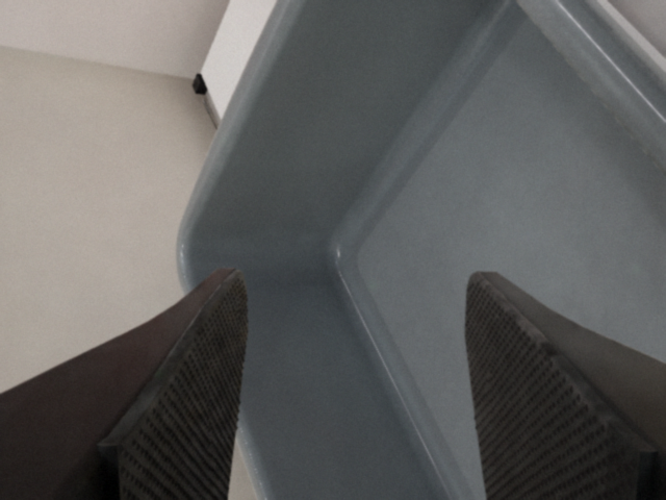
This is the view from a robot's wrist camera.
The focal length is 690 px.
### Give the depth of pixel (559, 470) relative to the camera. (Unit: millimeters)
Roughly 82 millimeters from the viewpoint.

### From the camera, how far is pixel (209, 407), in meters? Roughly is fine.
It's 0.10 meters away.

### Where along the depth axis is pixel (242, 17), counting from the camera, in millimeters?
It's 794 millimeters away.

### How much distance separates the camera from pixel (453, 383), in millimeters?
523 millimeters.

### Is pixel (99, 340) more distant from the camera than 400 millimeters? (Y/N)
Y

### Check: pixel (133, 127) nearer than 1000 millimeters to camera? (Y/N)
Y

